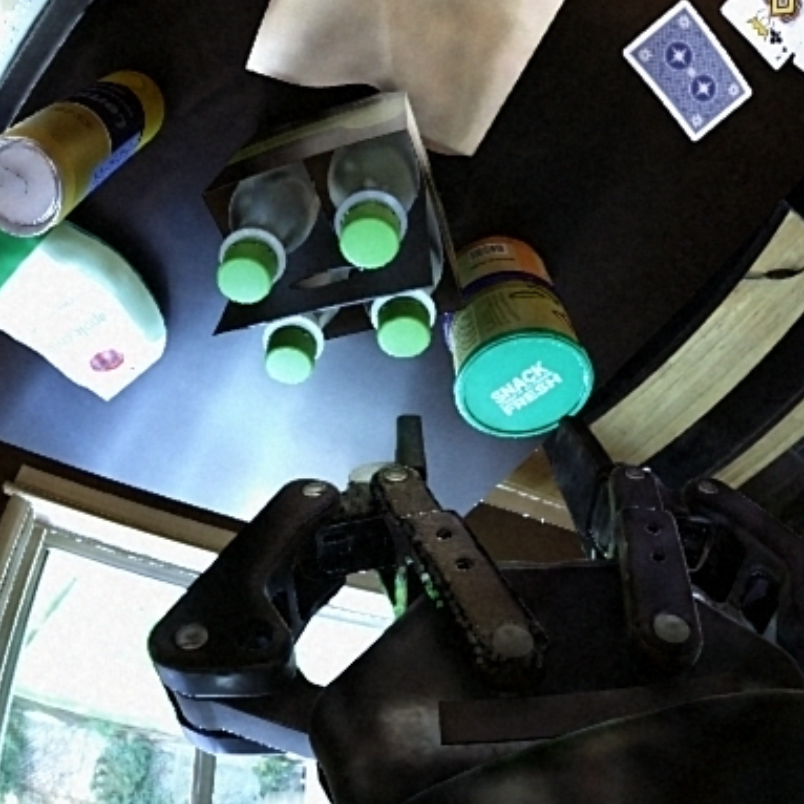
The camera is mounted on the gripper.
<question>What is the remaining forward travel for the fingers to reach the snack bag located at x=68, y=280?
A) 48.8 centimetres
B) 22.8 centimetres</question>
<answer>B)</answer>
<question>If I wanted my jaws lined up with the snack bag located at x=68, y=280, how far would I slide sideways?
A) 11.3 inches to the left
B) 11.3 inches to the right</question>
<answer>A)</answer>
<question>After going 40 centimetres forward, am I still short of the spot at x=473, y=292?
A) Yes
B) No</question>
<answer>B)</answer>
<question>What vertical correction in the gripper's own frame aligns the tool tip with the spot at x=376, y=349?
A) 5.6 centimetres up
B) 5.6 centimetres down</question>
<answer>B)</answer>
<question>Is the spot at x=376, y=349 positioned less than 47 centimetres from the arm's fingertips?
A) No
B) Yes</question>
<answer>B)</answer>
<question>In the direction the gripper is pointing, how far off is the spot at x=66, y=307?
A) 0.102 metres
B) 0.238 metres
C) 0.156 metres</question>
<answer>B)</answer>
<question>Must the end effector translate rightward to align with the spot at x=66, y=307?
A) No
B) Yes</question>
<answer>A)</answer>
